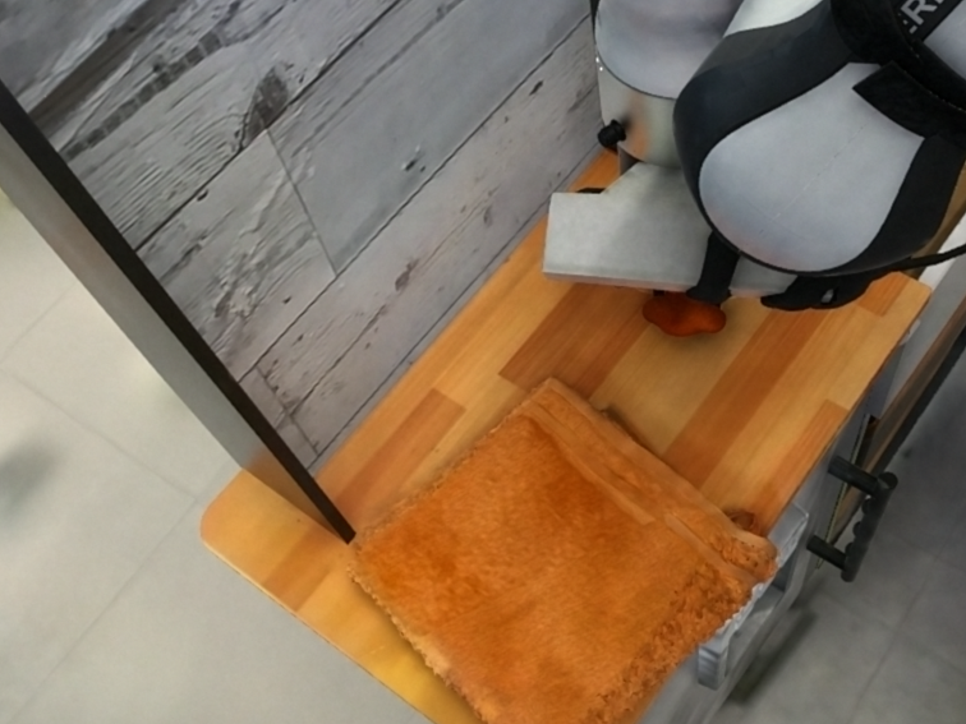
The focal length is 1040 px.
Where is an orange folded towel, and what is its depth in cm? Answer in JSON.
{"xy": [541, 618], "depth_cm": 57.7}
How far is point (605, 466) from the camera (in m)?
0.611
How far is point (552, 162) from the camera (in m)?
0.699
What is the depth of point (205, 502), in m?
1.318
